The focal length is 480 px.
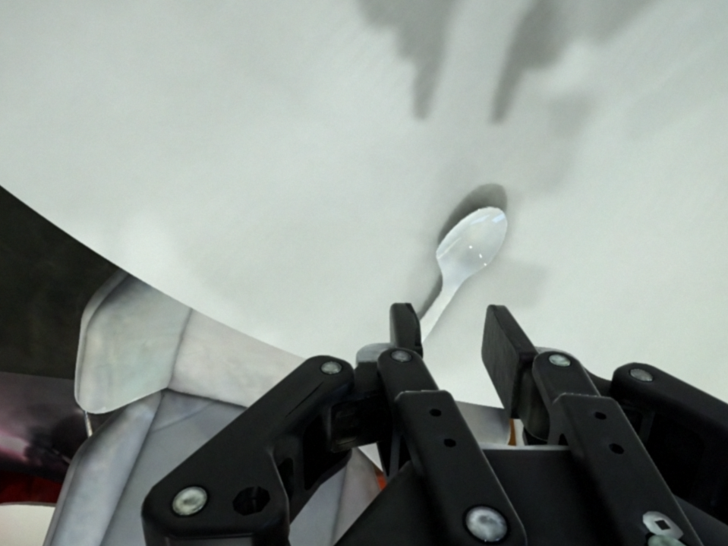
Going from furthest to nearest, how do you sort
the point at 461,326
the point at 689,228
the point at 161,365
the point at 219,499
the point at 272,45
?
the point at 161,365
the point at 461,326
the point at 689,228
the point at 272,45
the point at 219,499

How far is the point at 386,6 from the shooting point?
0.607 feet

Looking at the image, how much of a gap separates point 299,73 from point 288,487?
0.545ft

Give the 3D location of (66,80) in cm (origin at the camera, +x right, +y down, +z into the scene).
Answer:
(-13.3, -8.6, 21.3)

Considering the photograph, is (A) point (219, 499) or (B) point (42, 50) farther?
(B) point (42, 50)

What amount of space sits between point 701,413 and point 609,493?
0.045 metres

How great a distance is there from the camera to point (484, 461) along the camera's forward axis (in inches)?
3.30

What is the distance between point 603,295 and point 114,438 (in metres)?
0.802

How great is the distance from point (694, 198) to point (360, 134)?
0.168 metres

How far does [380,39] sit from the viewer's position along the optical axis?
19.4 cm

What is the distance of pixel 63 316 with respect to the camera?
4.970 feet

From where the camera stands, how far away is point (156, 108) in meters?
0.220

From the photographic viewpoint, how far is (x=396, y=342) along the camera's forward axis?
141mm

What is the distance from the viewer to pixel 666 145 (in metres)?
0.217

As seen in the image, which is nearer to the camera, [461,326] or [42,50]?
[42,50]

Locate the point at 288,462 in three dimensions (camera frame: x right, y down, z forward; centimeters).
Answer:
(-1.6, 4.0, 10.3)

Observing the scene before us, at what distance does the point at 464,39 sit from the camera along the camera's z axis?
0.192 metres

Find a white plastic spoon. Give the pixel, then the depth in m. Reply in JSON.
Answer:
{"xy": [464, 243], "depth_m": 0.262}
